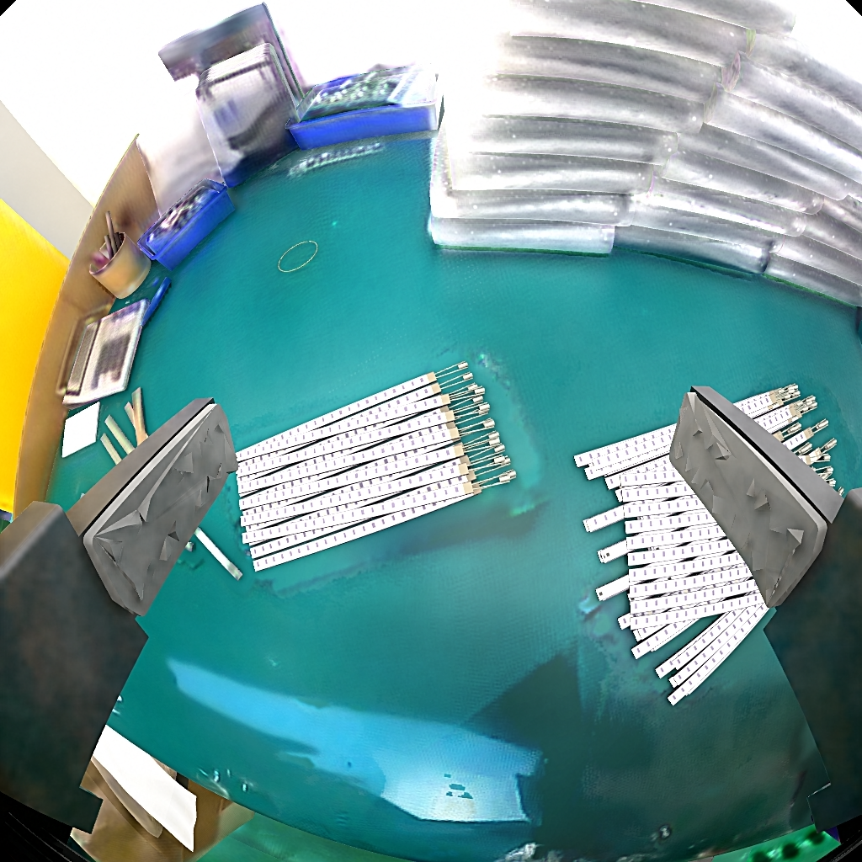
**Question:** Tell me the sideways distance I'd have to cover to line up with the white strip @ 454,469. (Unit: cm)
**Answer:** right by 0.8 cm

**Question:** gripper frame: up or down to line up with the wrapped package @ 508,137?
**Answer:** up

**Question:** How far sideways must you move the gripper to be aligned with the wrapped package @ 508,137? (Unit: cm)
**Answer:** right by 5.3 cm

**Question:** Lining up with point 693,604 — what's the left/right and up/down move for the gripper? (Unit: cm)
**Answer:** right by 21.3 cm; down by 22.8 cm

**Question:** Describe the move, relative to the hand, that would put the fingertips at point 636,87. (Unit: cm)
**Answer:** right by 16.1 cm; up by 17.7 cm; forward by 28.8 cm

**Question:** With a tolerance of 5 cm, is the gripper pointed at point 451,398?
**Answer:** nope

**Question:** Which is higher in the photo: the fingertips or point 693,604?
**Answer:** the fingertips

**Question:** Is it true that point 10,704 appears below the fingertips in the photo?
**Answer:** yep

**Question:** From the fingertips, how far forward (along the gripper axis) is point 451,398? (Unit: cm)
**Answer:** 28.5 cm

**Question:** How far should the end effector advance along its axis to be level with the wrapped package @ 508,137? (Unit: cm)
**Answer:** 32.3 cm

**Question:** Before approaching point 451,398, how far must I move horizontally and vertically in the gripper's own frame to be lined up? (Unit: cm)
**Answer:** right by 0.5 cm; down by 12.3 cm

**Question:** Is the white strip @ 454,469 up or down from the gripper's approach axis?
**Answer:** down

